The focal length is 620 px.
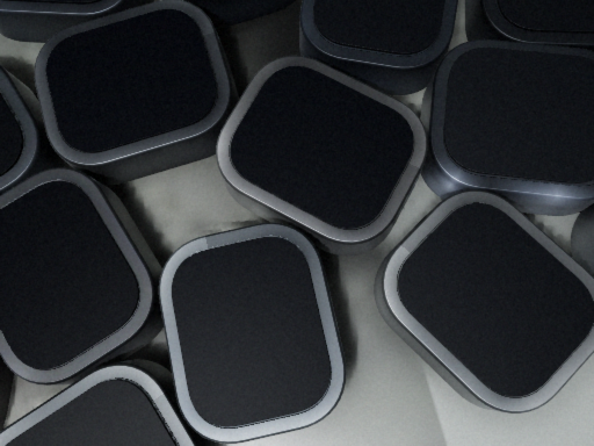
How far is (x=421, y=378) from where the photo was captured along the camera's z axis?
0.197 meters

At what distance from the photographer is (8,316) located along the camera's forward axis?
0.184 m

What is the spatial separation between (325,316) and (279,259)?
22 millimetres

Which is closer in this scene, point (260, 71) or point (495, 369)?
point (495, 369)

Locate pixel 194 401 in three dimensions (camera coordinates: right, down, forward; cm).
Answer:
(-2.9, 5.1, 17.7)

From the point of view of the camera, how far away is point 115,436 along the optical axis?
17.6cm

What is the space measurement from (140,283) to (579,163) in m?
0.137

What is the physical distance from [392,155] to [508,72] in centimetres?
4.6

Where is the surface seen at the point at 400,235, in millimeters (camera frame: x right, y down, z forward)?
(35, 4, 207)

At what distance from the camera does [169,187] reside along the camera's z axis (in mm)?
213

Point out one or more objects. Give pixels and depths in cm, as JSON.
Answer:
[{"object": "black-topped case", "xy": [275, 324], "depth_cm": 18.1}]

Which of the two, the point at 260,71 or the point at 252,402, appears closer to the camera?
the point at 252,402

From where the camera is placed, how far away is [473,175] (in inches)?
7.43

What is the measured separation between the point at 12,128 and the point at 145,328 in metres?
0.077

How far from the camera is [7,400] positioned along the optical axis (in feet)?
0.647

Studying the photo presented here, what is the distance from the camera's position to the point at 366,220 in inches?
7.32

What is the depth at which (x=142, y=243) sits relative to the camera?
200 mm

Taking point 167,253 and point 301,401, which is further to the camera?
point 167,253
